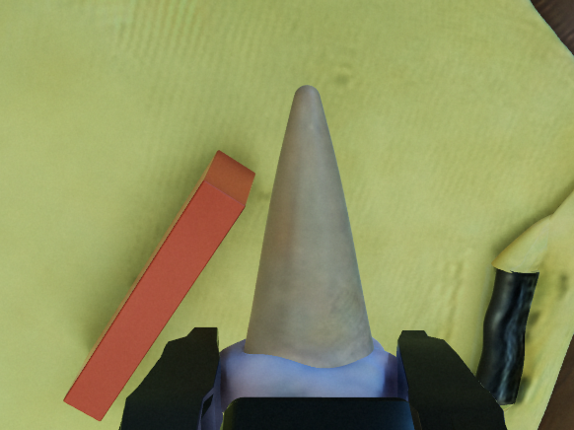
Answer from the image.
Operator: State the lateral offset of the orange block @ (169,263) with respect to the gripper tips. (Unit: cm)
Robot: About 3.7 centimetres left.
Operator: Is the orange block @ (169,263) still farther away than 2 centimetres along the line the tool tip is pointing? (yes/no)
Robot: yes
